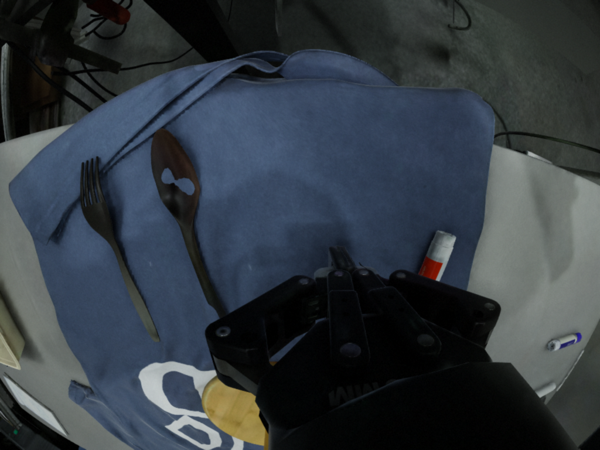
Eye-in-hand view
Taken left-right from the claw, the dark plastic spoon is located 11.7 cm to the left.
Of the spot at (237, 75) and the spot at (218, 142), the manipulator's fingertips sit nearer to the spot at (218, 142).
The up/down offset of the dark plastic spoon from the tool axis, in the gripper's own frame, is 7.8 cm up.
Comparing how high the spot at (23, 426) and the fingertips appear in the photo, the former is lower.
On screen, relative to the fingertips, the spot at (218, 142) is higher.
